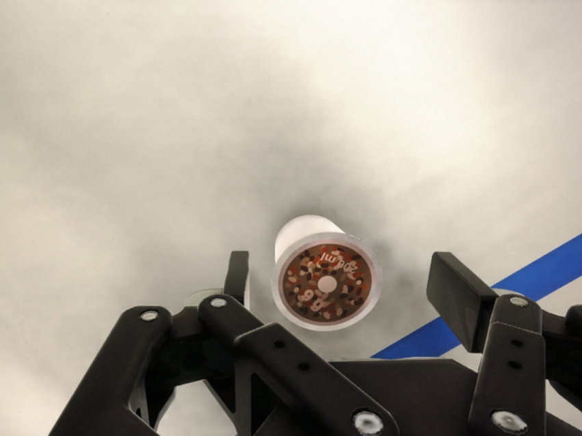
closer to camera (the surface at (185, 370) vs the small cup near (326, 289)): surface at (185, 370)
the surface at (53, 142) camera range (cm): 18.6
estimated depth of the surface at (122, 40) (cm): 17.5
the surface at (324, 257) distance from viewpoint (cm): 16.2
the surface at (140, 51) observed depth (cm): 17.7
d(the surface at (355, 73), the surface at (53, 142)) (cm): 14.5
